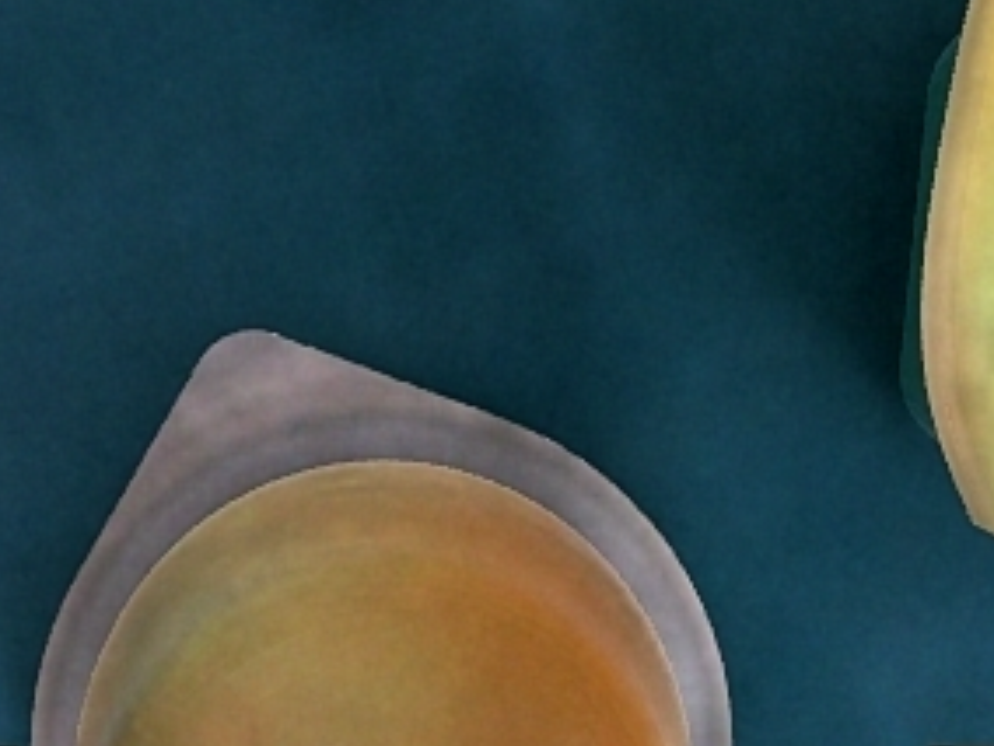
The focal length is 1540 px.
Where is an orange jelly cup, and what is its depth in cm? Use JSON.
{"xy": [334, 723], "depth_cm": 14.6}
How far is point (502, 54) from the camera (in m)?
0.197
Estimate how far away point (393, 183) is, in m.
0.197
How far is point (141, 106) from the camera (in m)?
0.196
